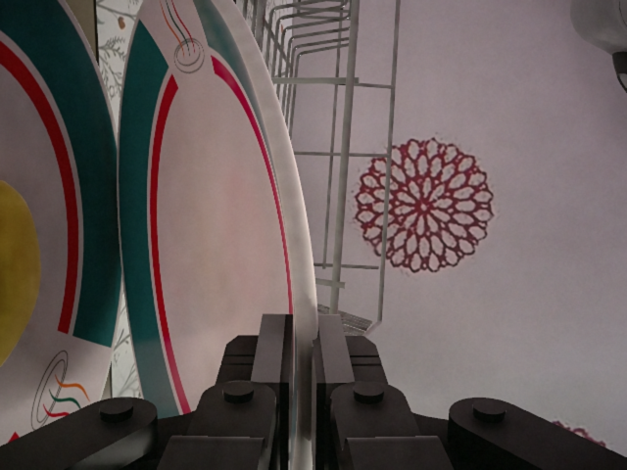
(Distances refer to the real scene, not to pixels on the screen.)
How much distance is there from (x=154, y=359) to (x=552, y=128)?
690mm

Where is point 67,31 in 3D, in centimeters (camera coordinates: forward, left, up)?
(24.6, 8.5, 7.0)

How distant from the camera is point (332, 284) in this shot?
392 millimetres

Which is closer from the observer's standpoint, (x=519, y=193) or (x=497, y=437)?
(x=497, y=437)

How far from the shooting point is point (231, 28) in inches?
6.21

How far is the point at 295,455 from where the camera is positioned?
5.79 inches

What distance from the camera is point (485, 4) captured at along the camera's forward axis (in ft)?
2.728

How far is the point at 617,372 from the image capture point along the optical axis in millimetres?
903

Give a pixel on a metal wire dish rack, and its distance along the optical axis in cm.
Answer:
[354,322], 61.1 cm

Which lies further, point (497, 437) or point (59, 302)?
point (59, 302)

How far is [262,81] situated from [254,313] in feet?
0.242

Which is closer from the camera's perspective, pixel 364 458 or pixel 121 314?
pixel 364 458

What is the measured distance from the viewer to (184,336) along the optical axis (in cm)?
26.3

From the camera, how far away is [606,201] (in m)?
0.859

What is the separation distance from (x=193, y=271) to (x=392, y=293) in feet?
2.285

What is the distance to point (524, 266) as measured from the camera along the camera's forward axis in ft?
2.928

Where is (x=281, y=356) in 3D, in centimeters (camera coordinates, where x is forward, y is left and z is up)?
(13.2, 0.6, -2.3)
